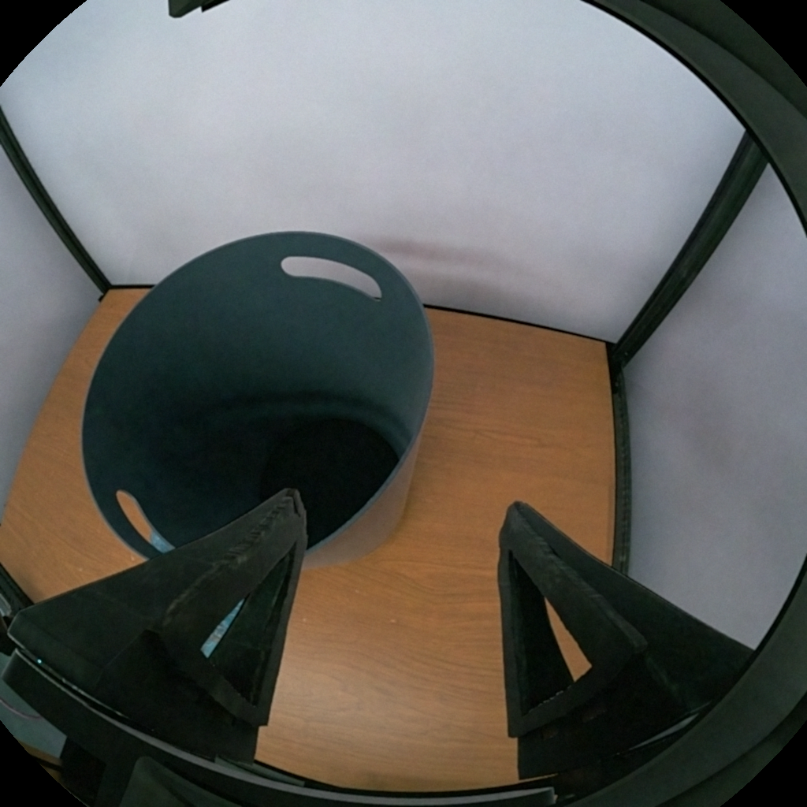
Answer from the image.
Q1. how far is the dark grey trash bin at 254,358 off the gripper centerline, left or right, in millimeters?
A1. 154 millimeters left, more or less.

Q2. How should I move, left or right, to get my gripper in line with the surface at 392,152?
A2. It's left for the surface at 392,152.

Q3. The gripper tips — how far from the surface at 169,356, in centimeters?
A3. 25.1 centimeters in a straight line.

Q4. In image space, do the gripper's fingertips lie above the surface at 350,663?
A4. Yep.

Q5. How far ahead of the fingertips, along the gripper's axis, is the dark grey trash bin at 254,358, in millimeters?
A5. Approximately 233 millimeters.

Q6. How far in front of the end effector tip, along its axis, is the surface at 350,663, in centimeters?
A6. The surface at 350,663: 8.4 centimeters.

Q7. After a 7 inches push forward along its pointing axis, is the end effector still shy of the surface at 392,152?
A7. Yep.

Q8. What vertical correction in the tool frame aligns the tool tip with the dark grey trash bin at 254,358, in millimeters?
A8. Go 33 millimeters down.

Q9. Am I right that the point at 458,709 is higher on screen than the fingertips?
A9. Nope.

